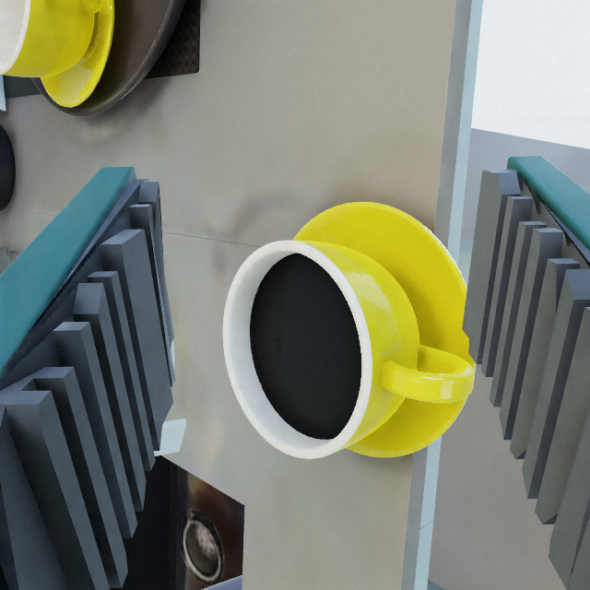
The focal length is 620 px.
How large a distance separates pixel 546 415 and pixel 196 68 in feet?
1.27

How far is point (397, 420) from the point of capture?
11.90 inches

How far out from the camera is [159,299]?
69mm

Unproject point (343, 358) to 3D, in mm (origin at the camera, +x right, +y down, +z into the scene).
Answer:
(21, 27, 265)

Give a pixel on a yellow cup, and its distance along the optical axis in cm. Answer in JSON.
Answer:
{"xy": [329, 355], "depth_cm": 27.1}

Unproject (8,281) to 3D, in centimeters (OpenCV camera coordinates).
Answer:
(-2.3, -0.1, 5.1)

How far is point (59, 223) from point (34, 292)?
1.3 cm

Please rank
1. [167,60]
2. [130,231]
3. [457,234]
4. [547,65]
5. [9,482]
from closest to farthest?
[9,482]
[130,231]
[457,234]
[167,60]
[547,65]

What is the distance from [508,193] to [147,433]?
45mm

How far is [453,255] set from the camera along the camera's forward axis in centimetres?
34.6

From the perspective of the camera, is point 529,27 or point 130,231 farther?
point 529,27

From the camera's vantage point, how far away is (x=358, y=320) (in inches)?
9.32

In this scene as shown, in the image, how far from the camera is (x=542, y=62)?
0.46 m

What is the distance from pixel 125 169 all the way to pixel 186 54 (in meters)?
0.36

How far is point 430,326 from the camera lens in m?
0.29

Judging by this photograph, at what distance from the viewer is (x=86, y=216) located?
62mm

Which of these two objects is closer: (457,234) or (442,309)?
(442,309)

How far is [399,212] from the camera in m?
0.28
